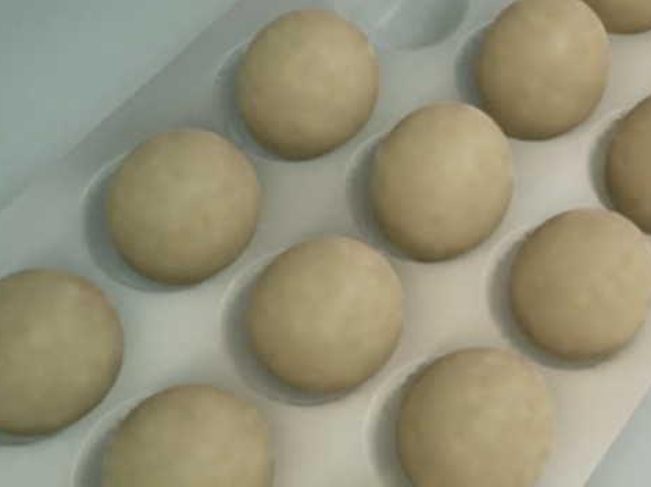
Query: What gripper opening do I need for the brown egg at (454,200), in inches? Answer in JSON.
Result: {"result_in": 1.7}
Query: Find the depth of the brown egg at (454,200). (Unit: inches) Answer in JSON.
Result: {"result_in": 12.7}
